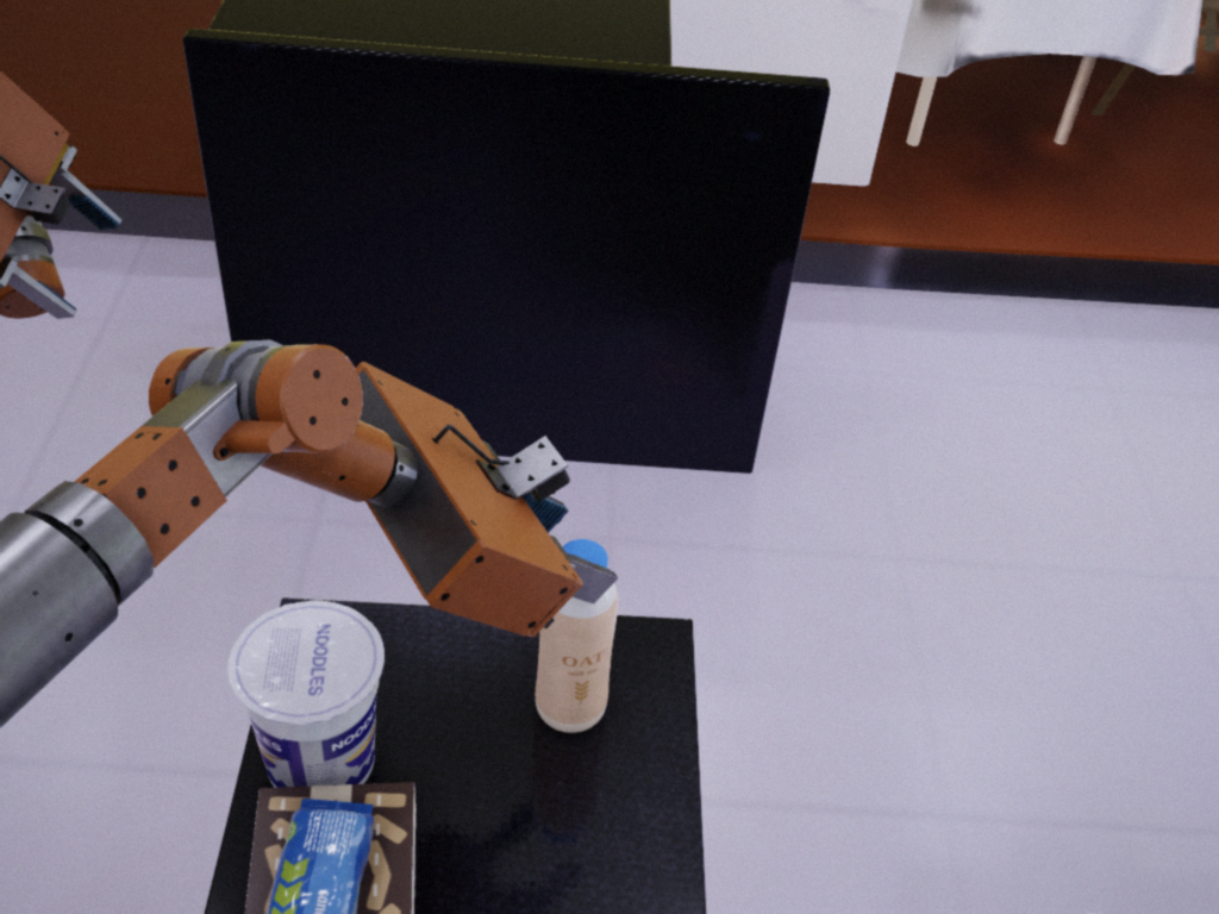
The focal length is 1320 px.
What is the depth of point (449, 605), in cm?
67.4
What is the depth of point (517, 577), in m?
0.69
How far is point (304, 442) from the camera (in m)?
0.55
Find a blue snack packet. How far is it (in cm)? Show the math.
Pixel: (330, 871)
Edges: (282, 851), (363, 868)
Span in pixels = √((363 - 282)² + (868 - 851)²) = 83 px
True span ≈ 5.0 cm
Depth = focal length · true span / span in pixels = 1320 · 5.0 / 83 = 79.5 cm
